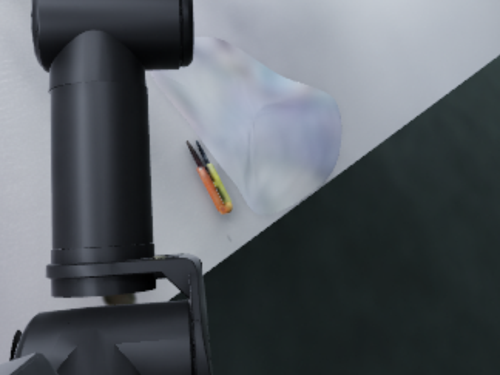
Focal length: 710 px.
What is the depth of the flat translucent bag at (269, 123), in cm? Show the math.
Real size ≈ 27.0 cm
Opposite edges: (204, 37), (317, 187)
Size in the image = sqrt((317 - 204)^2 + (187 - 37)^2) = 188 px
Distance from the camera = focal length * real size / size in the image = 710 * 27.0 / 188 = 102.0 cm
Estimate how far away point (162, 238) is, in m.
0.86
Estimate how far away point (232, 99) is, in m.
0.99
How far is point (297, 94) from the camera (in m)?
1.06
